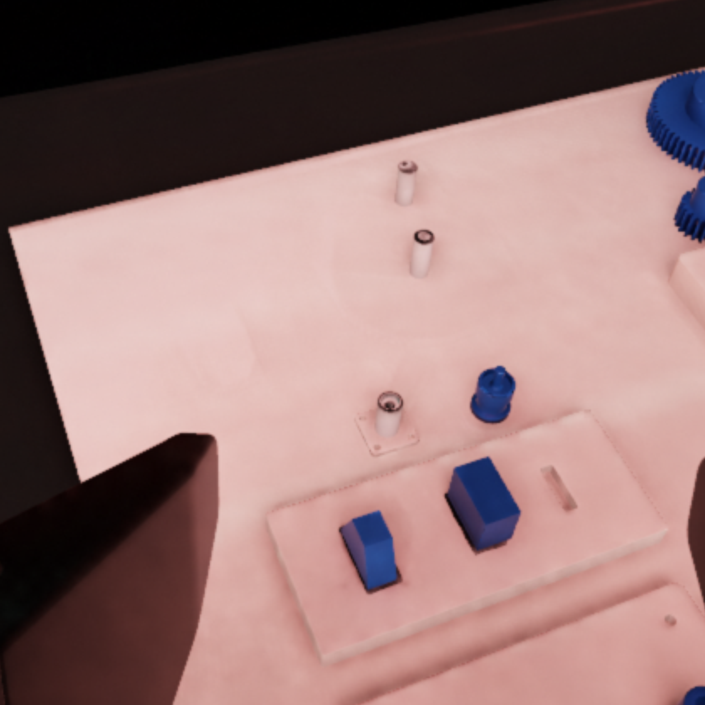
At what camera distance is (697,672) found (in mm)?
280

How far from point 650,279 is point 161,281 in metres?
0.189

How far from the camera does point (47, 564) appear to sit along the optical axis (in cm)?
7.0

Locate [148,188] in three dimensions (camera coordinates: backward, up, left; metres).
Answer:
(-0.416, 0.068, 0.085)

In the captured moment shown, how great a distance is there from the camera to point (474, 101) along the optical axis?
0.464 metres

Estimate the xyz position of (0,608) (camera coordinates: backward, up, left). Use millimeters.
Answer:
(-63, -16, 23)

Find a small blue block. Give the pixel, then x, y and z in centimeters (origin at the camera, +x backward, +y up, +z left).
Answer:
[360,537], at (-28.2, -5.3, -0.2)

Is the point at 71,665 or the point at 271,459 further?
the point at 271,459

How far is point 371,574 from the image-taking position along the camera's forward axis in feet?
0.940

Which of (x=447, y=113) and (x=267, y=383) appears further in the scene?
(x=447, y=113)

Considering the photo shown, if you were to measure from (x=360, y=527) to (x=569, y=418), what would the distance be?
9.1 centimetres

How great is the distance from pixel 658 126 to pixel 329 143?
0.143 meters

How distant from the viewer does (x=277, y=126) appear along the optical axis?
446 millimetres

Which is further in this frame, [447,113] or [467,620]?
[447,113]

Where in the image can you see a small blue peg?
(497,385)

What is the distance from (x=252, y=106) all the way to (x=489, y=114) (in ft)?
0.355

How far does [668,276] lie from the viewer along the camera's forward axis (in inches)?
15.37

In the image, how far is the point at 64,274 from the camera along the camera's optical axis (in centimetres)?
37.4

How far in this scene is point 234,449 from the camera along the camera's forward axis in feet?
1.080
